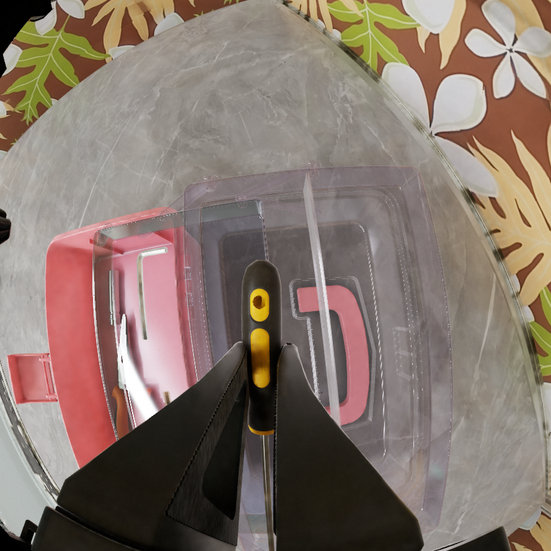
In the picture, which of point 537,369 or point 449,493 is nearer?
point 449,493

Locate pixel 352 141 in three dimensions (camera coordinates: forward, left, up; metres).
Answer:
(0.255, -0.082, 0.146)

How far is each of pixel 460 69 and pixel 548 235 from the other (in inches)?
7.63

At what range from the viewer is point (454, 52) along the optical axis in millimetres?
157

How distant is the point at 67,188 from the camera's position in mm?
276

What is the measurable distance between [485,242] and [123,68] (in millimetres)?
594

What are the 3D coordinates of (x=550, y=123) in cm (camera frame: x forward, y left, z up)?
(10.8, -22.9, 12.9)

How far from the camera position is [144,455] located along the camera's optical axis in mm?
35

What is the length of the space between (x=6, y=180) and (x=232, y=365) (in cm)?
59.3

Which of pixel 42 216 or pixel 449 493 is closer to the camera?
pixel 449 493

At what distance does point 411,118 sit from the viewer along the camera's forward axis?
0.28 metres

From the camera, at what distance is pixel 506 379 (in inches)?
8.30

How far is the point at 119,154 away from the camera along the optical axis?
0.28 meters

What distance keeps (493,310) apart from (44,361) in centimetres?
46.2

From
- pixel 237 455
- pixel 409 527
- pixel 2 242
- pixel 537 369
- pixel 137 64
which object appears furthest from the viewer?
pixel 137 64

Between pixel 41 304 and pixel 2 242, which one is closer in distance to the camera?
pixel 2 242

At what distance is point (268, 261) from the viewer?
3.58 inches

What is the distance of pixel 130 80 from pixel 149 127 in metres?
0.14

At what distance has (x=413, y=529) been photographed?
0.02 m

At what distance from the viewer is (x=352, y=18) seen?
0.24 meters

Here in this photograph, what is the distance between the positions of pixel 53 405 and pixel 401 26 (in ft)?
2.14

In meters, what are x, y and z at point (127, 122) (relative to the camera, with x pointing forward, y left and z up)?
(0.281, 0.203, 0.205)

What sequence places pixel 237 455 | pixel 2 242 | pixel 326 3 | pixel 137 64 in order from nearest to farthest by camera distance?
pixel 237 455, pixel 2 242, pixel 326 3, pixel 137 64
